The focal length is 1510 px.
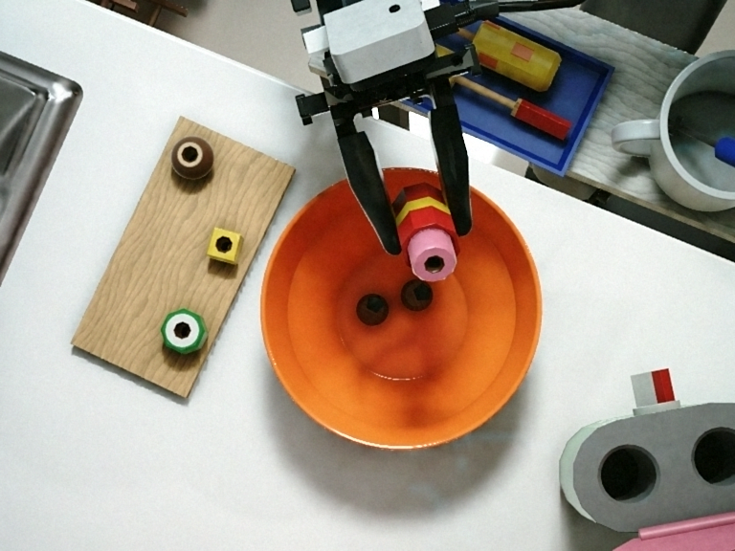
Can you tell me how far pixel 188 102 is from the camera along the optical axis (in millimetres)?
908

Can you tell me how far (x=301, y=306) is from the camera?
0.868m

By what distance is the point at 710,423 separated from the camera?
31.33 inches

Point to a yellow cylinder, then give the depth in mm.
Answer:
(514, 65), 959 mm

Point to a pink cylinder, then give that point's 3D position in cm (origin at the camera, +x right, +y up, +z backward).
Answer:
[438,258], at (3.5, 0.8, -74.4)

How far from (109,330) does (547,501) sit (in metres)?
0.275

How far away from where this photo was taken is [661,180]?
3.140 ft

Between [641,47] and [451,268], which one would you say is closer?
[451,268]

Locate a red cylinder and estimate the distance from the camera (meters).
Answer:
[428,205], 0.758 meters

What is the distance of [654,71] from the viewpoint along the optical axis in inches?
38.77

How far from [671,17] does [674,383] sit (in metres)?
0.325

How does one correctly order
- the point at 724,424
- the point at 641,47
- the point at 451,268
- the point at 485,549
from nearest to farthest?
the point at 451,268 → the point at 724,424 → the point at 485,549 → the point at 641,47

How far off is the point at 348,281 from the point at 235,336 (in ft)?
0.244

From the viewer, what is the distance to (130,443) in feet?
2.914

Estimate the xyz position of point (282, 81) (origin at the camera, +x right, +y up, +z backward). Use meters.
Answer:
(-0.051, 0.117, -0.907)

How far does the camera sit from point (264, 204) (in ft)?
2.923

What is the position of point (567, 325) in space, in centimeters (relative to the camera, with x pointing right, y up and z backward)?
(11.7, -3.0, -88.6)

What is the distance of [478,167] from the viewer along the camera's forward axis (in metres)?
0.897

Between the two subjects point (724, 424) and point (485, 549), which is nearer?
point (724, 424)

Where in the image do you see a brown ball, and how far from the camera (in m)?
[187,143], 0.876 m

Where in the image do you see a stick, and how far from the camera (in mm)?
(525, 108), 963 mm

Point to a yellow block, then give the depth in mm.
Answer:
(222, 236), 874 mm

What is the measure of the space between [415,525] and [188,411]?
0.490ft
